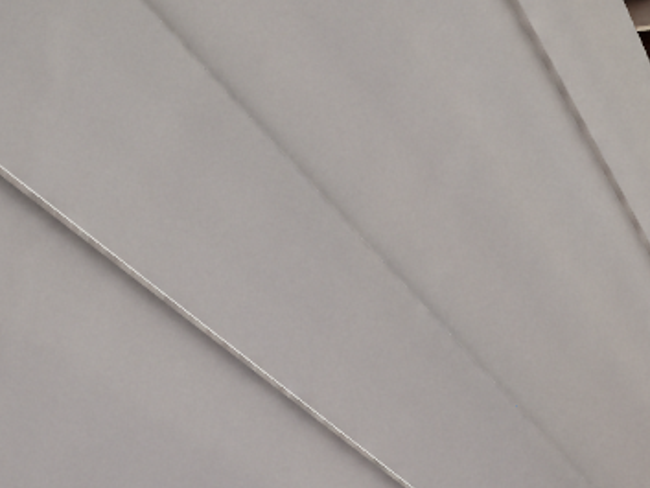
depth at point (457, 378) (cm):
78.4
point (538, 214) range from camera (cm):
87.0
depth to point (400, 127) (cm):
70.8
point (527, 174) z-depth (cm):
84.8
